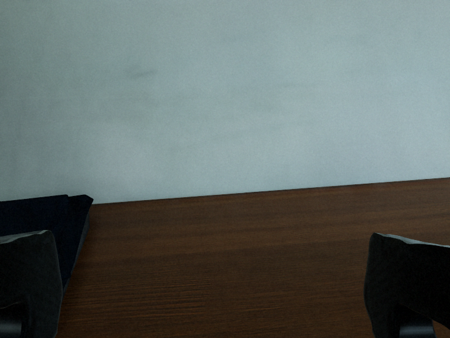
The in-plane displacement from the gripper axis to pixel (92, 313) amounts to 11.1 centimetres to the left and 19.9 centimetres down.
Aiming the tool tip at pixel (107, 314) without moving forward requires 9.8 centimetres to the left and 19.8 centimetres down.
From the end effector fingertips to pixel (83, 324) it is 33.7 centimetres.
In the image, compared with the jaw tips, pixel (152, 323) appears lower.
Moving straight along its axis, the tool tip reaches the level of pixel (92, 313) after 25.9 centimetres.
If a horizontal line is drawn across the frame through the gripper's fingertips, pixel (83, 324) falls below it.
